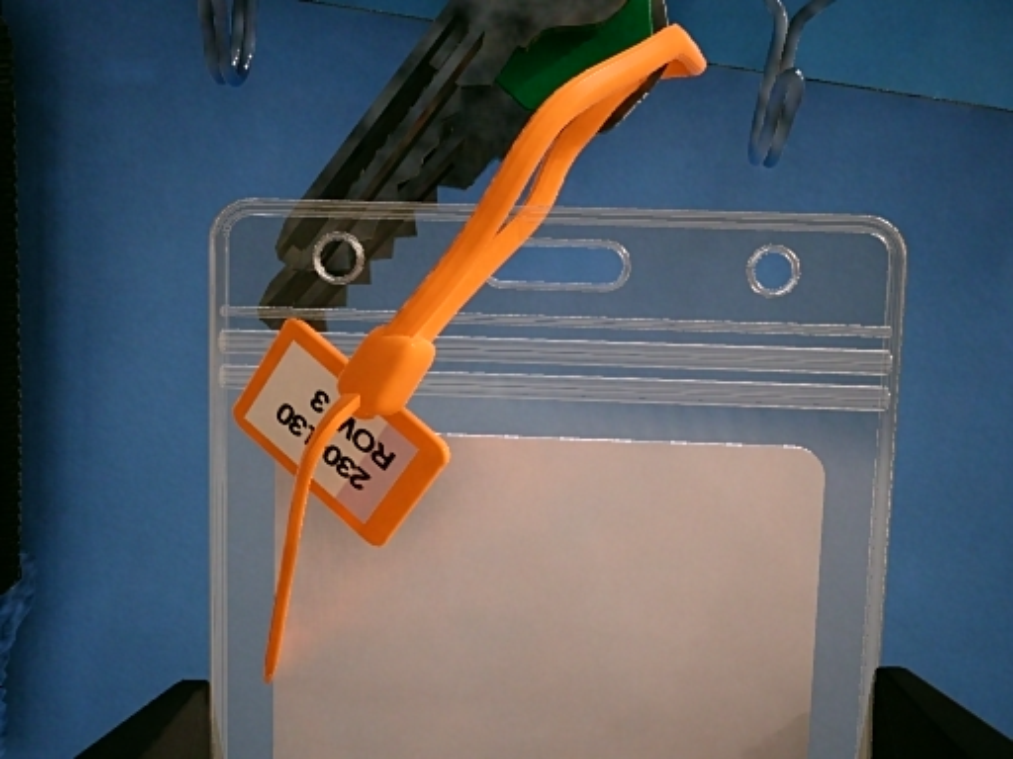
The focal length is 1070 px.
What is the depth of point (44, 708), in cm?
23.7
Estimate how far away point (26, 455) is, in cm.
21.5
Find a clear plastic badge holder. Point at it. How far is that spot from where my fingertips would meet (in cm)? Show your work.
Where the fingertips would meet: at (536, 722), depth ≈ 11.1 cm
Clear plastic badge holder: at (513, 514), depth ≈ 10.6 cm
Ahead = object depth - fingertip depth = 10.6 - 11.1 = -0.5 cm
Right of the fingertips ≈ -0.2 cm
Down from the fingertips ≈ -2.2 cm
Distance = √(ahead² + right² + down²) = √((-0.5)² + (-0.2)² + (-2.2)²) = 2.3 cm
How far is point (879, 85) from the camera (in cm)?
17.2
